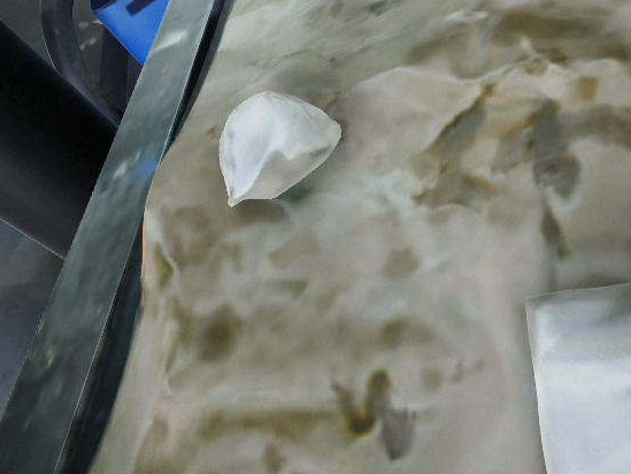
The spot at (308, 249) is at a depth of 8.7 in.
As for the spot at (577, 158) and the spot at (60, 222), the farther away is the spot at (60, 222).
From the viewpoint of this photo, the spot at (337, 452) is 6.7 in away.
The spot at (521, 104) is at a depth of 8.1 in.
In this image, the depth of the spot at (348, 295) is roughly 7.9 in.
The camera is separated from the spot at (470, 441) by 6.0 in.
